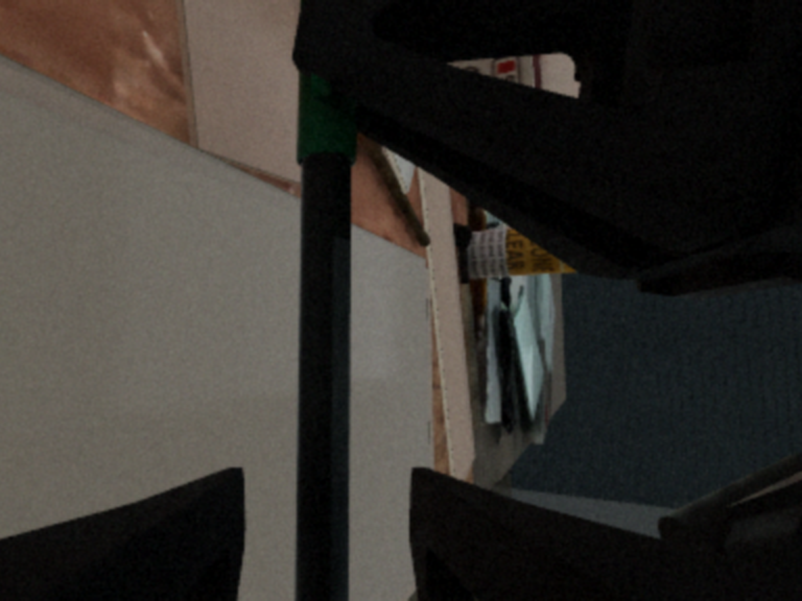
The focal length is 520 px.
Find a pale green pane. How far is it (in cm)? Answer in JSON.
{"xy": [529, 368], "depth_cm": 73.0}
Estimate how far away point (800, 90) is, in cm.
6.7
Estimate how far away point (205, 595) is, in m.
0.08
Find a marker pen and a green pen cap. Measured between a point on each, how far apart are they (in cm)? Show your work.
Marker pen: pixel (312, 491), depth ≈ 9.5 cm
Green pen cap: pixel (326, 109), depth ≈ 10.0 cm
Offset across the image ≈ 7.2 cm
Depth offset = 10.0 − 9.5 = 0.5 cm
Distance = √(offset across the image² + depth offset²) = √(7.2² + 0.5²) = 7.2 cm
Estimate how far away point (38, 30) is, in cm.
14.3
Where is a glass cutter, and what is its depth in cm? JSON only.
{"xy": [408, 213], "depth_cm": 38.7}
